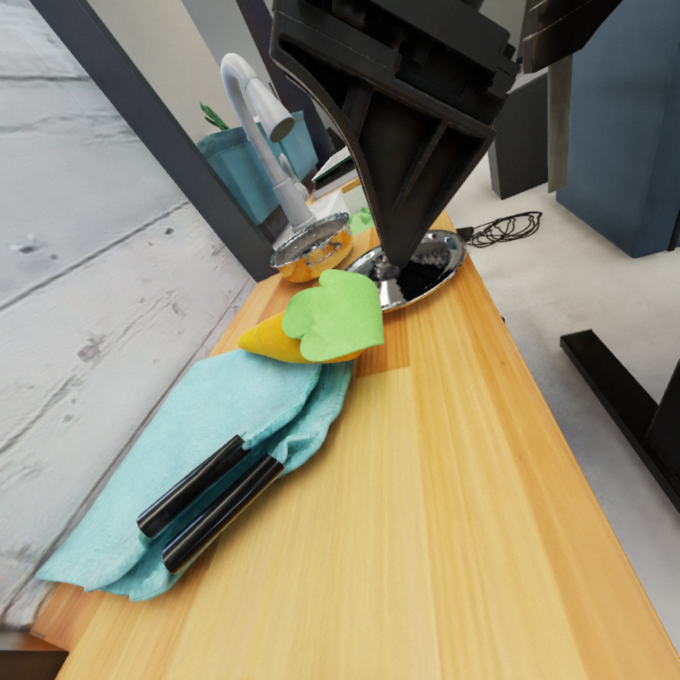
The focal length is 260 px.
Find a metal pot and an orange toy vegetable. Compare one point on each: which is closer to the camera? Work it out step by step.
Metal pot: at (308, 254), depth ≈ 24.3 cm
Orange toy vegetable: at (343, 332), depth ≈ 10.4 cm
Compare the depths: 10.4 < 24.3
Closer: orange toy vegetable
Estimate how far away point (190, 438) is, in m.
0.152
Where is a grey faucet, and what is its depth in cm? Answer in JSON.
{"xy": [280, 116], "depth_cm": 30.7}
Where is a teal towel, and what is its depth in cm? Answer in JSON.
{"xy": [231, 405], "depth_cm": 16.6}
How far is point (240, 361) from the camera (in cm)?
19.7
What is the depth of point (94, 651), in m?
0.106
